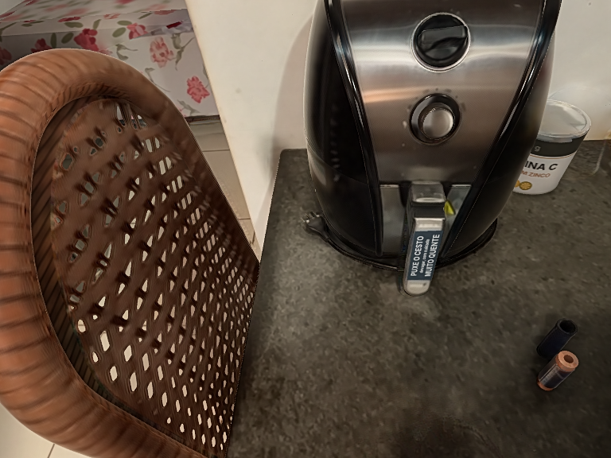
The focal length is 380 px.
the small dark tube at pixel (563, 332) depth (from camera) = 0.371m
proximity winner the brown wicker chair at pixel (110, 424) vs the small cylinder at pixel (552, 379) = The brown wicker chair
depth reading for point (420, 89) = 0.336m
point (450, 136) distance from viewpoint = 0.349m
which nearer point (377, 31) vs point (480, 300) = Point (377, 31)
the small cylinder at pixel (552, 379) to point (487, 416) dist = 0.072m
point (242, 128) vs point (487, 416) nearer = Point (487, 416)
